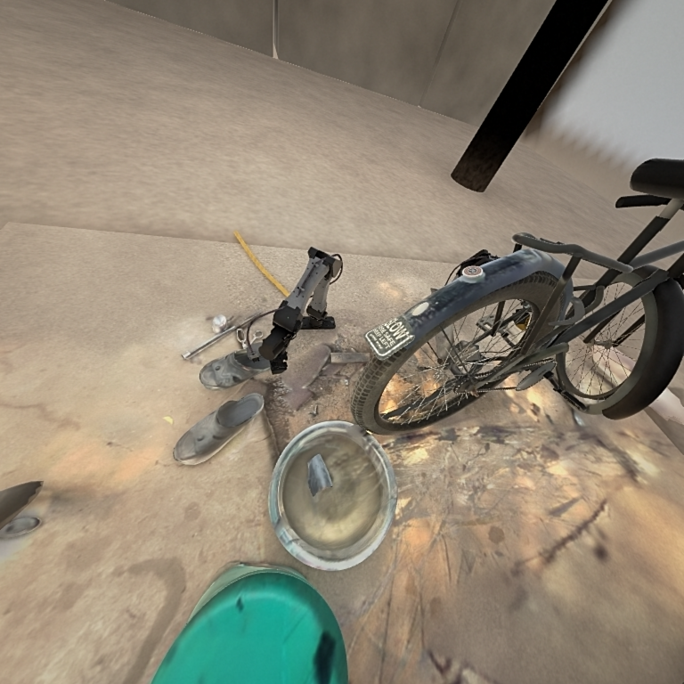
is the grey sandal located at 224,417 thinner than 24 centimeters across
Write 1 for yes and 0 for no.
1
